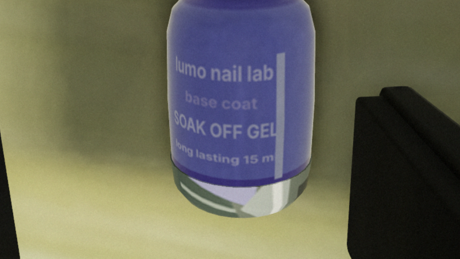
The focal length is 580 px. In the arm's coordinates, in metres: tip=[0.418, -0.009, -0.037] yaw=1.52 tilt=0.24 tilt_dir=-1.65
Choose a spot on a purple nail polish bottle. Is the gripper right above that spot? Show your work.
Purple nail polish bottle: at (214, 98)
Going straight down, the gripper lands at: (220, 99)
Offset right in the image ≈ -0.001 m
Offset up in the image ≈ 0.000 m
Image right, in the arm's axes = (cos(yaw), sin(yaw)) = (cos(1.52), sin(1.52)) = (0.051, 0.999)
Image up, in the arm's axes = (-sin(yaw), cos(yaw)) = (-0.999, 0.051)
Move = offset right × image right + offset up × image up = -0.001 × (0.051, 0.999) + 0.000 × (-0.999, 0.051) = (0.000, -0.001) m
New position = tip + move = (0.418, -0.009) + (0.000, -0.001) = (0.418, -0.010) m
Distance to move = √(0.000² + (-0.001)²) = 0.001 m
Lined up (within 0.02 m)? 0.001 < 0.02, so yes
